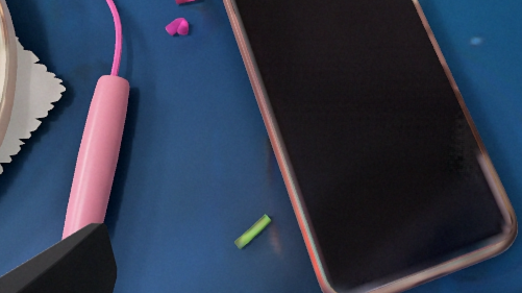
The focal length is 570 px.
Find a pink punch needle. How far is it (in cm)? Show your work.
Pixel: (103, 127)
Edge pixels: (78, 154), (116, 162)
Size in pixels = sqrt((116 - 78)**2 + (162 - 154)**2) = 39 px
Actual size ~ 1.3 cm
Distance from the camera = focal length * actual size / size in pixels = 570 * 1.3 / 39 = 19.0 cm
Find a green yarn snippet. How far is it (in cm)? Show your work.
Pixel: (250, 235)
Edge pixels: (236, 245), (268, 217)
Size in pixels = sqrt((268 - 236)**2 + (245 - 217)**2) = 43 px
Actual size ~ 1.5 cm
Distance from the camera = focal length * actual size / size in pixels = 570 * 1.5 / 43 = 19.9 cm
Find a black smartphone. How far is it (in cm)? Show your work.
Pixel: (339, 67)
Edge pixels: (264, 125), (446, 63)
Size in pixels = sqrt((446 - 264)**2 + (125 - 63)**2) = 192 px
Actual size ~ 7.9 cm
Distance from the camera = focal length * actual size / size in pixels = 570 * 7.9 / 192 = 23.5 cm
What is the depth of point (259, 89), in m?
0.221
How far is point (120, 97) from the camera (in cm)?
21.3
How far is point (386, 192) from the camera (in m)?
0.213
